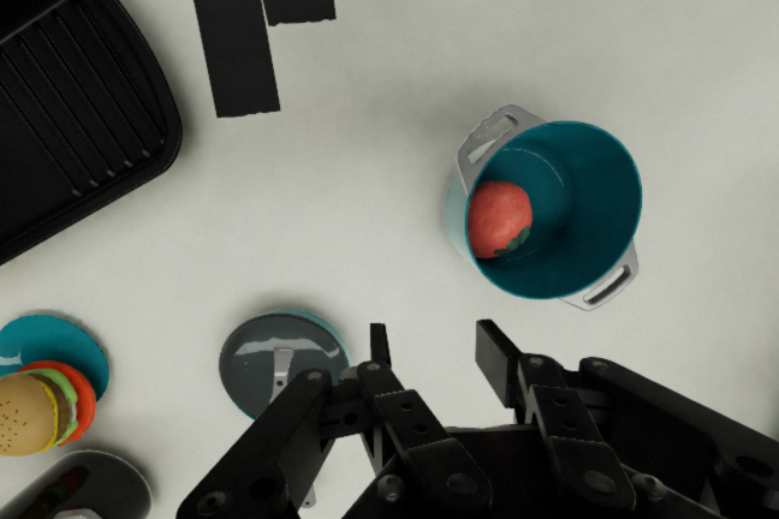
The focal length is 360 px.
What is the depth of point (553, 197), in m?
0.302
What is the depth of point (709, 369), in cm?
35.6
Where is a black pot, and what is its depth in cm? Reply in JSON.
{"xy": [66, 512], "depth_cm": 29.5}
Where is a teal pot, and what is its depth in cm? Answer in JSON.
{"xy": [599, 190], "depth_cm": 26.2}
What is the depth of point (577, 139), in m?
0.242
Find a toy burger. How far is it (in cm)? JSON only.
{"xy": [39, 424], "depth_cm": 28.9}
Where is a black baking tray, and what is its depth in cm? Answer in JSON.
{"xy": [27, 73], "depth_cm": 26.9}
